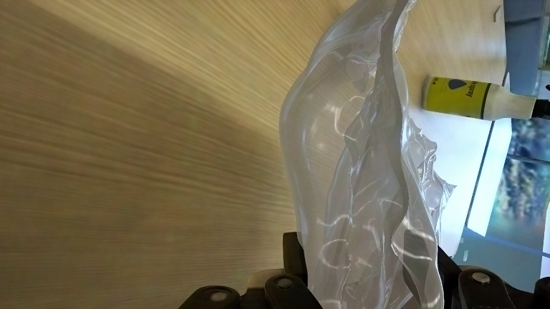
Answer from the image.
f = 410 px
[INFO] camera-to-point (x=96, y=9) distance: 21.7 cm
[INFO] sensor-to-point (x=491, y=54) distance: 144.7 cm
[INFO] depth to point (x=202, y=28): 28.3 cm
